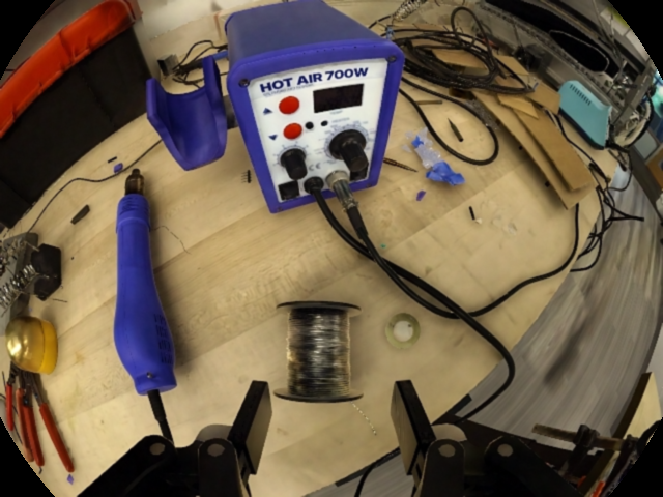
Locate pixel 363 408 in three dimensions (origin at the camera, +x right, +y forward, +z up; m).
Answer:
(0.023, 0.158, -0.114)

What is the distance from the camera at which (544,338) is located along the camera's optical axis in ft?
3.335

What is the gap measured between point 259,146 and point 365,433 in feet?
0.680

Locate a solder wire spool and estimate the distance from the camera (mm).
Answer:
(320, 362), 130 mm

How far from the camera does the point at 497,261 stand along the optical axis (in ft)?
0.670

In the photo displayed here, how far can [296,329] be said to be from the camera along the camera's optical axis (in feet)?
0.463

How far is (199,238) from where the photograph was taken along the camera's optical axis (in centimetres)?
21.2

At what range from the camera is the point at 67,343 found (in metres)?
0.160

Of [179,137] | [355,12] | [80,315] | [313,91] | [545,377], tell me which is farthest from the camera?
[545,377]

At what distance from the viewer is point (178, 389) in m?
0.158

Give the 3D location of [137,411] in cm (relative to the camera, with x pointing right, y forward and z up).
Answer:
(-16.8, 14.4, -14.1)

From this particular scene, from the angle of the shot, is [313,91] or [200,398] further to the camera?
[200,398]

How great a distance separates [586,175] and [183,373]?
0.492m

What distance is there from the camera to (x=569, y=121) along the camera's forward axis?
316mm

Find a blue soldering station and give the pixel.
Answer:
(332, 132)

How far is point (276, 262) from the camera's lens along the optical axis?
0.203 metres

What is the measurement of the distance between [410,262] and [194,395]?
0.206 m

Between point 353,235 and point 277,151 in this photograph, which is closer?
point 277,151

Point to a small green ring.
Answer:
[409,331]

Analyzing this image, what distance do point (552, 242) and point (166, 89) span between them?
2.066 ft
